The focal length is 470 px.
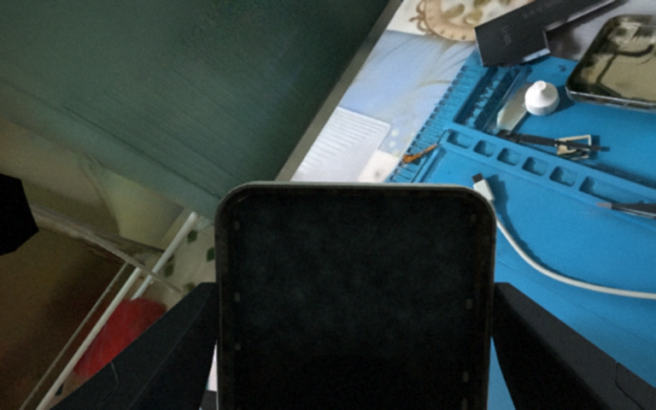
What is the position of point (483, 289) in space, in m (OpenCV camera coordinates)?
(0.040, 0.022, 0.121)

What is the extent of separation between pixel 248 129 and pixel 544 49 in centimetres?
119.3

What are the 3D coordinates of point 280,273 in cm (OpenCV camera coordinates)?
(-1.3, 1.9, 12.6)

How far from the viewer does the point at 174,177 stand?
132.8cm

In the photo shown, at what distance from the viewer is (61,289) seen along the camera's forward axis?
1601mm

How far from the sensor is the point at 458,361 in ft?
0.419

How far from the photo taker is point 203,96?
51.54 inches

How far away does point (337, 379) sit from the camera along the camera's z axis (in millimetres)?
130

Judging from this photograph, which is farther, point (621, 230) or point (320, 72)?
point (320, 72)

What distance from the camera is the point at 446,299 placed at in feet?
0.413

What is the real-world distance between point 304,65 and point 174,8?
0.444 metres

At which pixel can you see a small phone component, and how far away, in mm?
(563, 144), 293 mm

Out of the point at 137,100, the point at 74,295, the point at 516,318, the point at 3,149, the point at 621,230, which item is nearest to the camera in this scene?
the point at 516,318

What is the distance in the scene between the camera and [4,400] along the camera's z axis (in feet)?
5.340

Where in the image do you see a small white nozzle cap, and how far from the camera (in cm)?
(542, 99), 30.1 cm

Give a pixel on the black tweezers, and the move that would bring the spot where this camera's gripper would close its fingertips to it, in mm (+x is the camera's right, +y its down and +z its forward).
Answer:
(633, 207), offset (156, -23, 123)

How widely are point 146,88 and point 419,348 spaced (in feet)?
4.028

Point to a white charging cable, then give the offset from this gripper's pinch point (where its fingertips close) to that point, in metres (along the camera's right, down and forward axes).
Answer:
[575,282], offset (0.129, 0.017, 0.131)

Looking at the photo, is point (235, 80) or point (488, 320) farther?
point (235, 80)

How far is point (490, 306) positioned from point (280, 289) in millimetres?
55

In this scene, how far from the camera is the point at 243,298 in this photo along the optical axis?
0.127m
